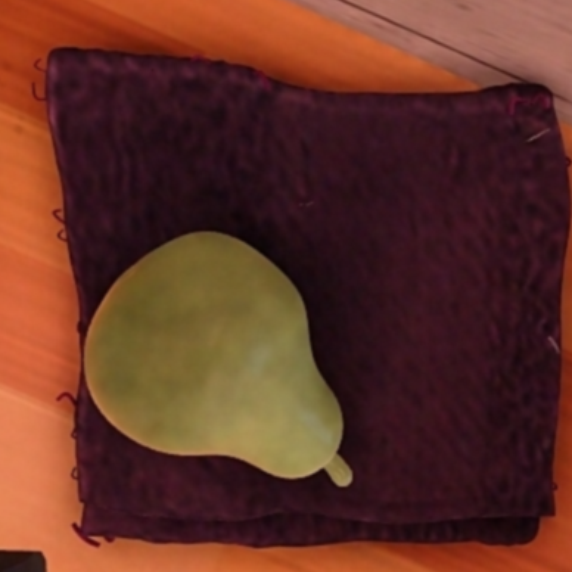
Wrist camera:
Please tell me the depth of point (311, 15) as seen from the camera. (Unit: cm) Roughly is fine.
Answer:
14 cm
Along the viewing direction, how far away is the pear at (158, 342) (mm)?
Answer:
96 mm
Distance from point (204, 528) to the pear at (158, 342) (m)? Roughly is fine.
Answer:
0.06 m
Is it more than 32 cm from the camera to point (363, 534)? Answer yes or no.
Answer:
No
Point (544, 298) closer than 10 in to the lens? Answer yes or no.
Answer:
Yes
